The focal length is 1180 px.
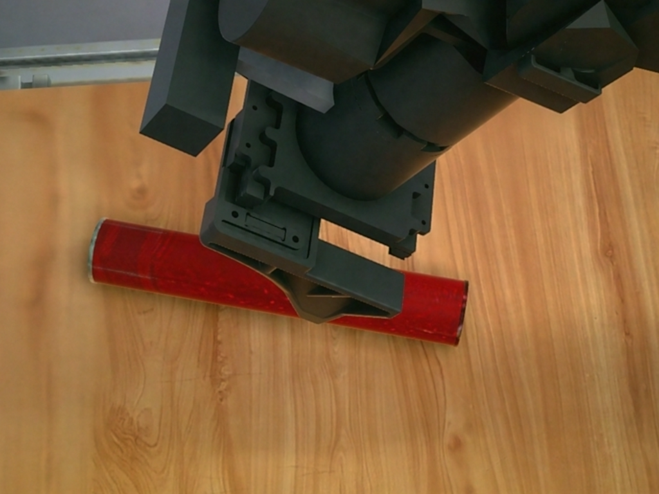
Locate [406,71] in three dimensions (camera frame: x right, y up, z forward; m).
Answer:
(0.029, 0.067, 0.453)

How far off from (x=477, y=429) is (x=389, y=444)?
0.052 meters

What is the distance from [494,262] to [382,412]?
121 millimetres

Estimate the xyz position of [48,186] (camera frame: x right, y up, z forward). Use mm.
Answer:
(-180, 39, 758)

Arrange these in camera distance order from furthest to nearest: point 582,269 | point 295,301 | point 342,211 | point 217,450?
point 582,269, point 217,450, point 295,301, point 342,211

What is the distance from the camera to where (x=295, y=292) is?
1.886 feet

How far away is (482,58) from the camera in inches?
17.26

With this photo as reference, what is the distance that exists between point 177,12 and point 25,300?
30.5 cm

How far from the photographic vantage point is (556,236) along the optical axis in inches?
29.41

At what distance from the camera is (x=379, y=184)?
506 millimetres

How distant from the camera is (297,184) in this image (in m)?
0.503

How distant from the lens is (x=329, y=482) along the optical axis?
26.79 inches

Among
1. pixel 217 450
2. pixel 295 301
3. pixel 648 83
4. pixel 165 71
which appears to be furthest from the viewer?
pixel 648 83

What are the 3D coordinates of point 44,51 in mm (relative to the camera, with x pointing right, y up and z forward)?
(-206, 141, 856)

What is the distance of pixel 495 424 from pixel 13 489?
0.923ft

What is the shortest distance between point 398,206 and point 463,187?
23.8 cm

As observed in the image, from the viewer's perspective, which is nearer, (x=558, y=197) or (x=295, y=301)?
(x=295, y=301)

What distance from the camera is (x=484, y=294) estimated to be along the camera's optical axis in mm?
730

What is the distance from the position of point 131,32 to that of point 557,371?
39.1cm

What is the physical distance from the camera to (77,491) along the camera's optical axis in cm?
67.7

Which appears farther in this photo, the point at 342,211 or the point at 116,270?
the point at 116,270

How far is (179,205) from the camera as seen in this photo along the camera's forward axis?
0.753 metres
